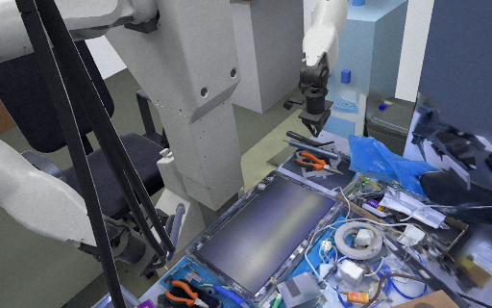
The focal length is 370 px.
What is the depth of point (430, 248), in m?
0.881
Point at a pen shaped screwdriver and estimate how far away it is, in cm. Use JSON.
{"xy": [334, 156], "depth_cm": 119.0}
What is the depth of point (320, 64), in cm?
100.7
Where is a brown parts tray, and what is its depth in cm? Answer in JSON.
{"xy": [432, 235], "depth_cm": 94.5}
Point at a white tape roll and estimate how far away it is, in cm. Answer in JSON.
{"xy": [341, 232], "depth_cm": 97.6}
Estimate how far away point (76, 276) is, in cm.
193.2
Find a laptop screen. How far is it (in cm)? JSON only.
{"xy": [273, 248], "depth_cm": 97.5}
